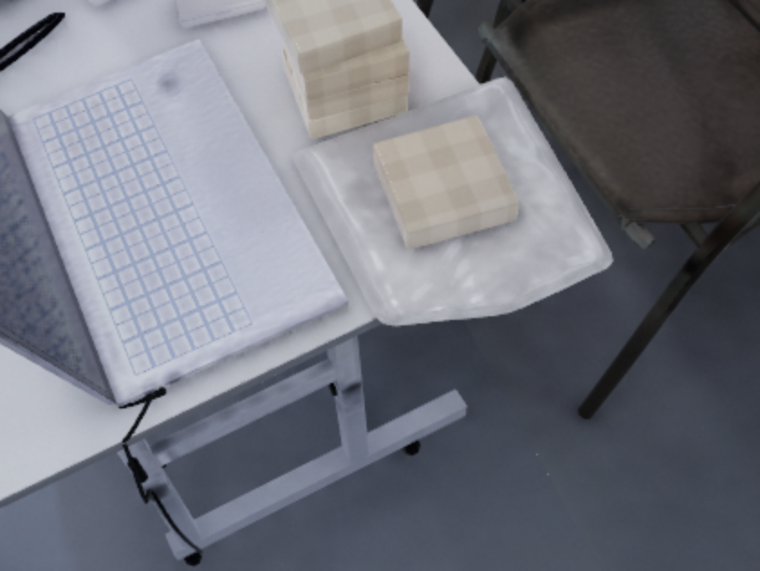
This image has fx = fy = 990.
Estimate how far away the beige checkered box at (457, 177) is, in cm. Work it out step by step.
Physical span ≈ 10.3 cm
Endpoints: (386, 198), (501, 165)
Span in the image = sqrt((501 - 386)^2 + (198 - 165)^2) = 120 px
Distance from the camera = focal length * physical span / span in the image = 990 * 10.3 / 120 = 85.0 cm
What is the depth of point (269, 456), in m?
1.524
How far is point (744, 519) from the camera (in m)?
1.385
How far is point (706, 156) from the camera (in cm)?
122.2
